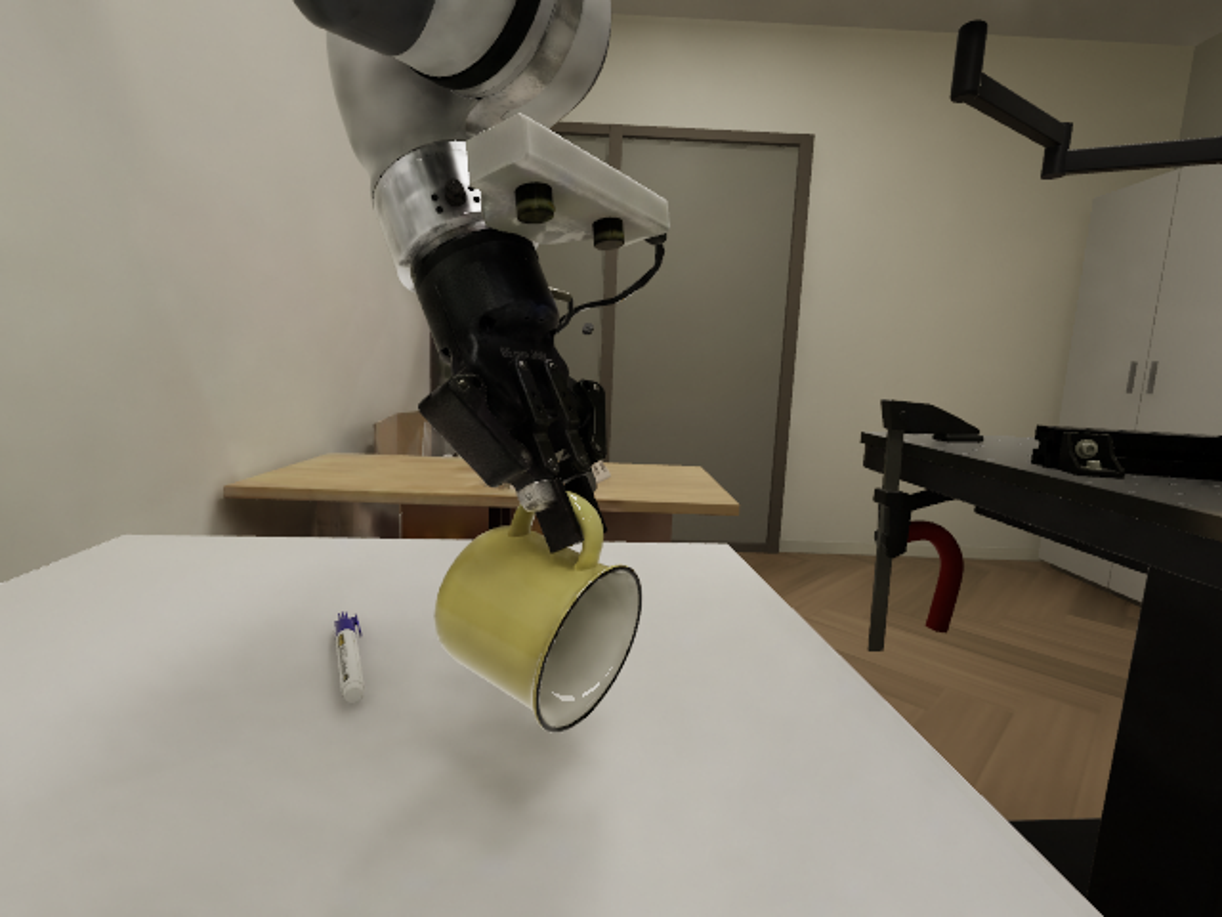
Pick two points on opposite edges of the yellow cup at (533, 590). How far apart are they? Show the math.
Physical size ≈ 12.1 cm
Opposite edges: (471, 541), (626, 662)
Size in the image = √((626 − 471)² + (662 − 541)²) = 197 px
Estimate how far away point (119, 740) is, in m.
0.363
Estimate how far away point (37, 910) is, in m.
0.252
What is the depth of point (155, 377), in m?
1.177
